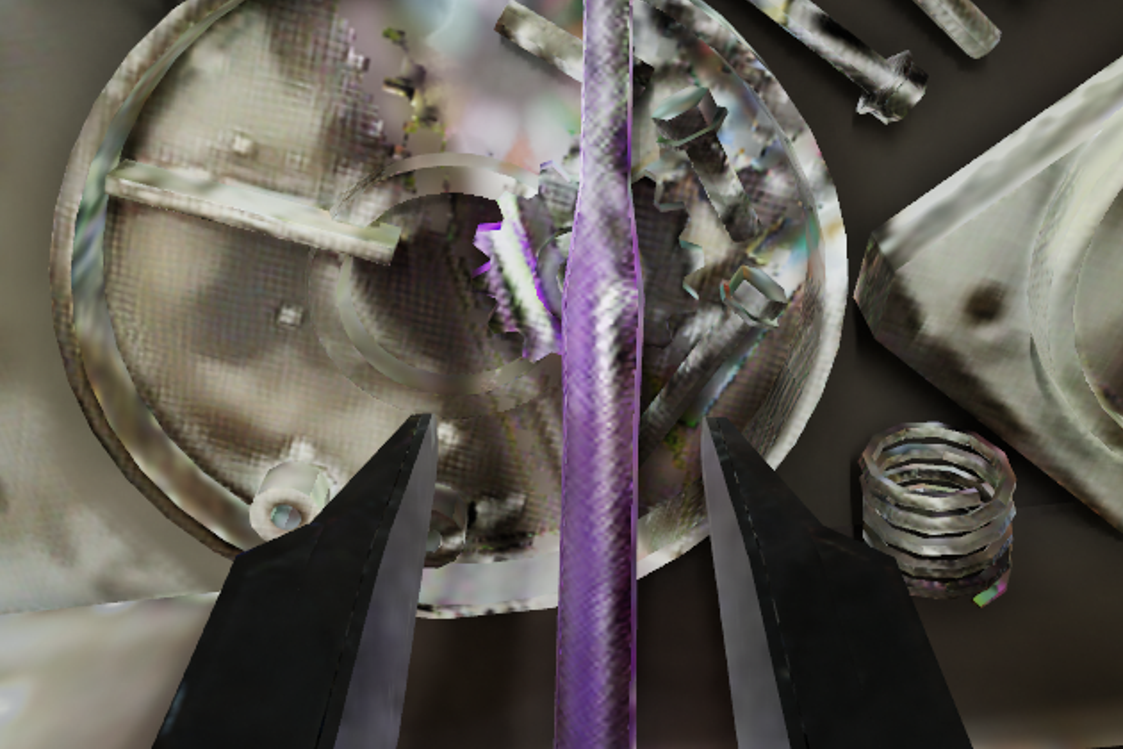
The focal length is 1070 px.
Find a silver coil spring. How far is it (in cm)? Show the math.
Position in the image: (936, 500)
Endpoints: (936, 423), (936, 598)
Span in the image = 598 − 423 = 175 px
Physical span ≈ 2.8 cm
Distance = focal length × physical span / span in the image = 1070 × 2.8 / 175 = 17.1 cm
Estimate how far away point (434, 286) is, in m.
0.166
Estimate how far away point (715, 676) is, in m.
0.160
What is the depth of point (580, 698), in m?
0.137
